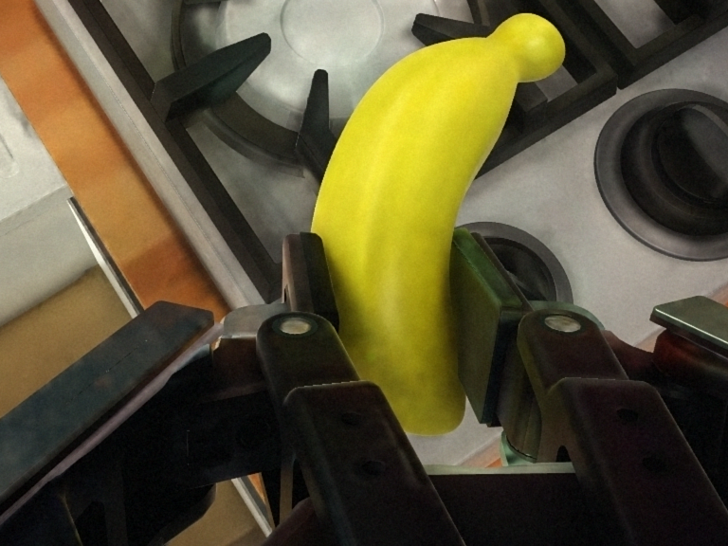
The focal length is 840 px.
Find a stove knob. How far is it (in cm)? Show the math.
Position in the image: (677, 171)
Opposite edges: (680, 102), (680, 233)
Span in the image = 233 - 102 = 131 px
Physical span ≈ 4.3 cm
Depth = focal length * physical span / span in the image = 840 * 4.3 / 131 = 27.6 cm
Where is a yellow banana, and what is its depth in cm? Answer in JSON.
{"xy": [402, 195], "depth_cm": 15.5}
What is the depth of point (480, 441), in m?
0.249
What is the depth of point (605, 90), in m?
0.277
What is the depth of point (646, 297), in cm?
26.3
